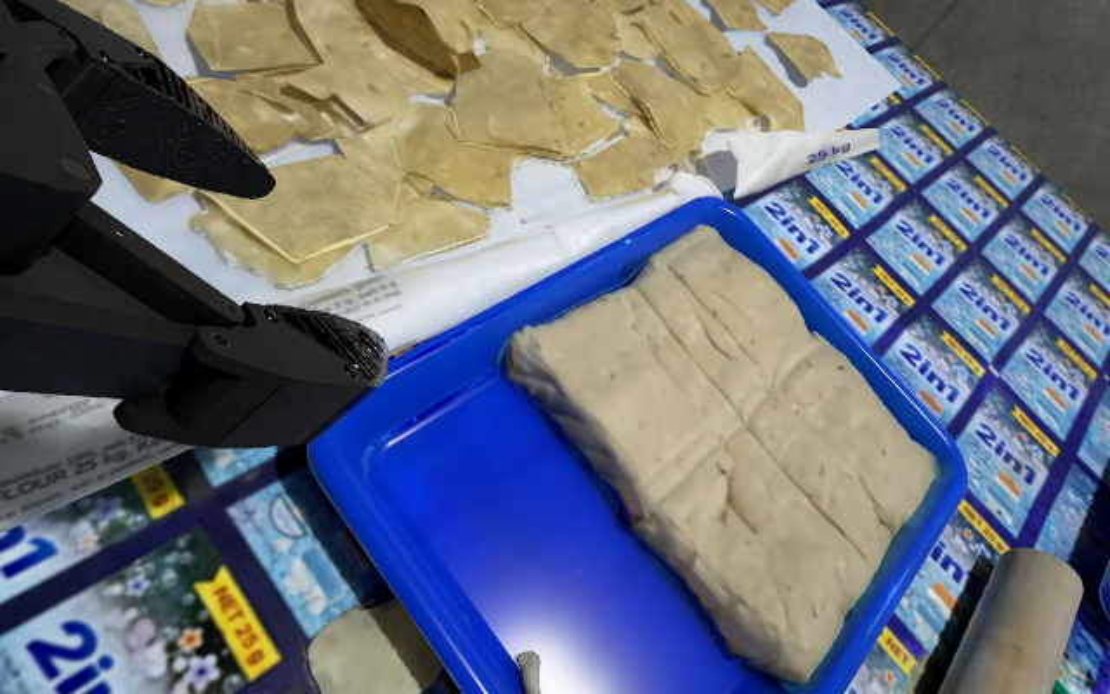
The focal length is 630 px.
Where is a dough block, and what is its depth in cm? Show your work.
Pixel: (741, 521)
Opposite edges: (617, 290), (861, 593)
Apparent size = √((861 − 617)² + (593 − 290)²) = 389 px
Real size ≈ 21.0 cm
Distance from the camera = focal length × real size ÷ apparent size = 630 × 21.0 ÷ 389 = 34.0 cm
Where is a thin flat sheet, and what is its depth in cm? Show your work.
Pixel: (689, 35)
Opposite edges: (655, 5), (728, 77)
Apparent size = √((728 − 655)² + (77 − 5)²) = 103 px
Real size ≈ 9.6 cm
Distance from the camera = focal length × real size ÷ apparent size = 630 × 9.6 ÷ 103 = 58.7 cm
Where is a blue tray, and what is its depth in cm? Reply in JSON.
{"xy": [541, 524], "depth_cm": 31.6}
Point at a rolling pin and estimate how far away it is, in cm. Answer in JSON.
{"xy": [1012, 646], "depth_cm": 33.7}
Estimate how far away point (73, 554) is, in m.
0.247
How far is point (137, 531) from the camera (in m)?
0.258
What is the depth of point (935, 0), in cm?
101.9
